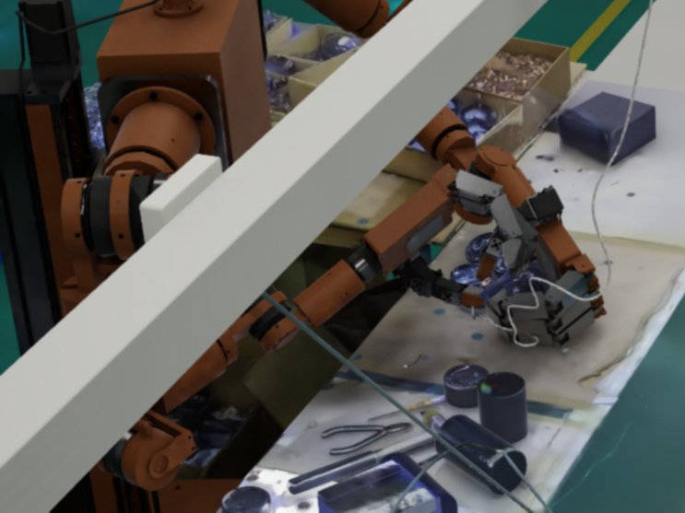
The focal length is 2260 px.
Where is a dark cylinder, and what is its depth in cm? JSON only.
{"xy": [501, 394], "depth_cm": 298.8}
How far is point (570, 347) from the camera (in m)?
3.219
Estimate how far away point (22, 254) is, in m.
3.160
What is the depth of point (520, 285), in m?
3.320
